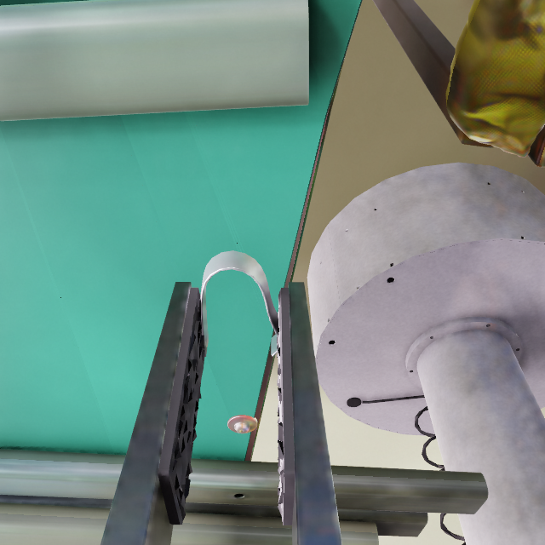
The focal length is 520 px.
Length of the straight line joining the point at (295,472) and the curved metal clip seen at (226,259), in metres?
The distance of the point at (295,472) from the curved metal clip seen at (226,259) is about 0.053m.

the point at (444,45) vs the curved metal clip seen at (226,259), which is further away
Between the curved metal clip seen at (226,259) and the point at (444,45), the one that lies farther from the camera is the point at (444,45).

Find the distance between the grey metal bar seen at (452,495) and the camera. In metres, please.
From the viewpoint of this photo, the grey metal bar seen at (452,495) is 0.288m away.

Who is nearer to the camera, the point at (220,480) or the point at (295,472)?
Between the point at (295,472) and the point at (220,480), the nearer to the camera turns out to be the point at (295,472).

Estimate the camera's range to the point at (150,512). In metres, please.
Seen from the camera, the point at (150,512) lies at a depth of 0.090m.

